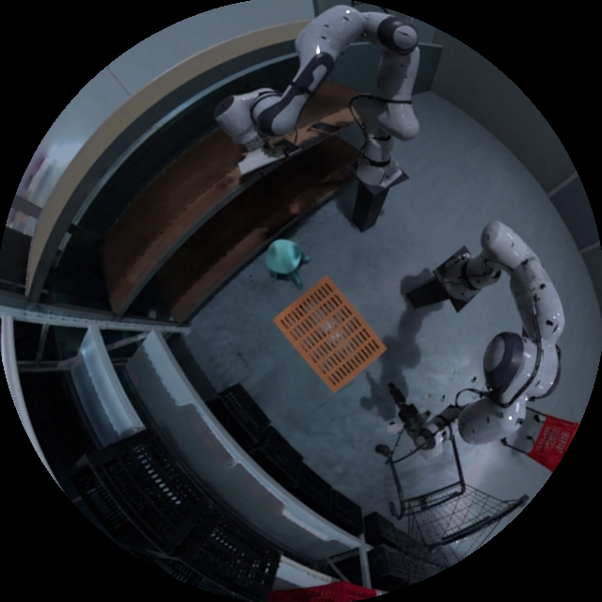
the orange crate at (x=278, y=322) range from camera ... 1.000 meters.
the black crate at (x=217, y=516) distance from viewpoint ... 0.364 meters.
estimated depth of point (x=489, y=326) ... 1.092 meters.
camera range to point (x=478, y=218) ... 1.206 meters.
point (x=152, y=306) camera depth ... 1.421 meters.
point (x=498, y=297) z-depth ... 1.107 meters.
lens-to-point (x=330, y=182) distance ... 1.253 meters.
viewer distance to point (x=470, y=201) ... 1.232 meters.
